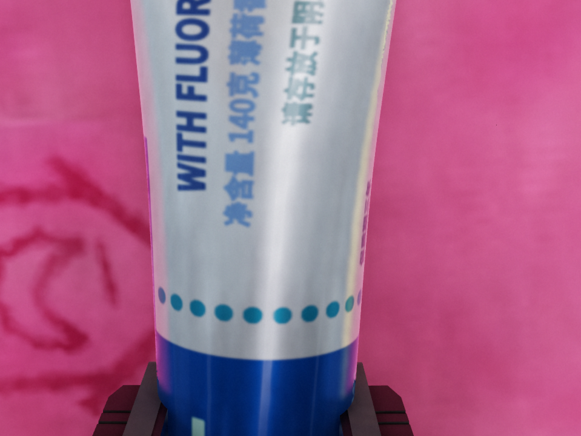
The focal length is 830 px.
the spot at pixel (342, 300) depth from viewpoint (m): 0.146
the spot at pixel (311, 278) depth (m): 0.142
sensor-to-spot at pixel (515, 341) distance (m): 0.208
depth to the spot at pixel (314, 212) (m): 0.139
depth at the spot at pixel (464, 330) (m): 0.207
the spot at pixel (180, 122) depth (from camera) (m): 0.141
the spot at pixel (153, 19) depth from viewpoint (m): 0.143
